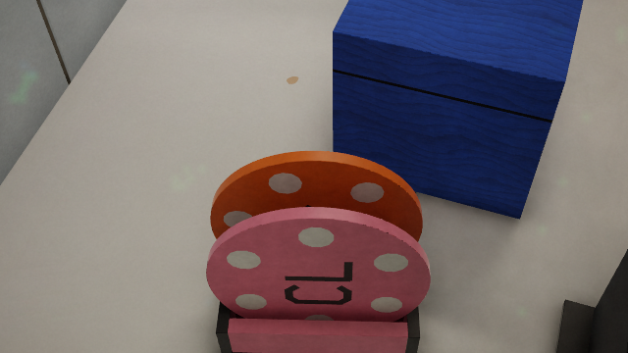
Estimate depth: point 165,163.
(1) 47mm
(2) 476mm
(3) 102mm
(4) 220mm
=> 2
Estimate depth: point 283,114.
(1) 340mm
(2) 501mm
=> 2
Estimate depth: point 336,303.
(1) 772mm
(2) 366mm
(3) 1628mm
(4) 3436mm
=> 2
